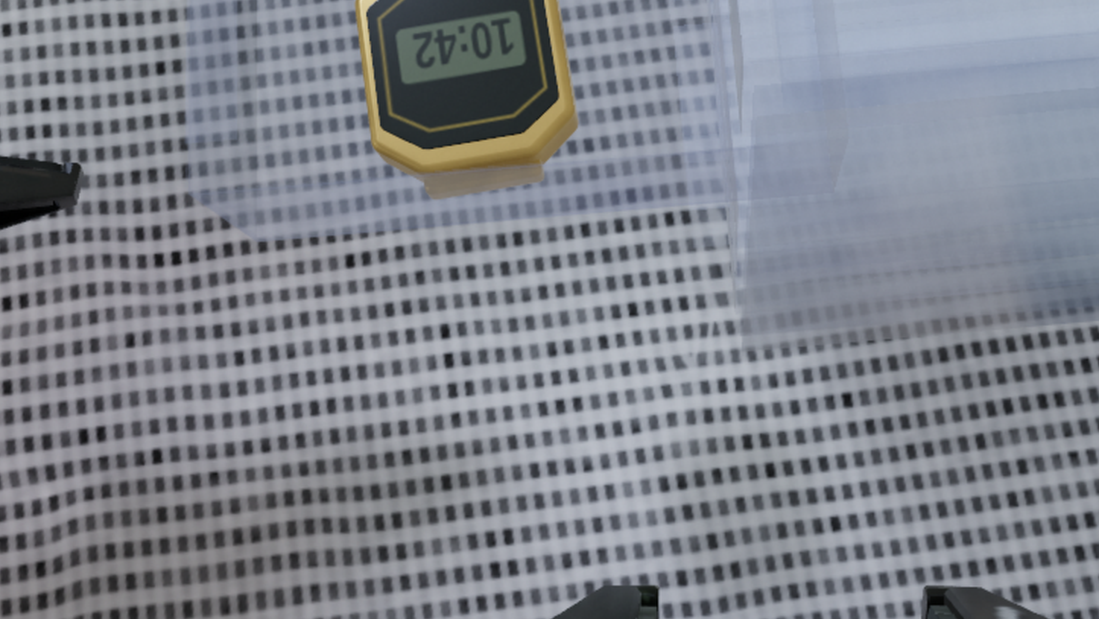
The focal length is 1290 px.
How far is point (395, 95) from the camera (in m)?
0.195
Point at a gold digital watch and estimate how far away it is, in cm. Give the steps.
Location: (494, 82)
Edges: (363, 70), (566, 45)
Apparent size = √((566 − 363)² + (70 − 45)²) = 205 px
Physical size ≈ 3.1 cm
Depth = focal length × physical size ÷ apparent size = 1290 × 3.1 ÷ 205 = 19.5 cm
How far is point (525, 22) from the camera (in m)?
0.198
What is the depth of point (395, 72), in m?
0.196
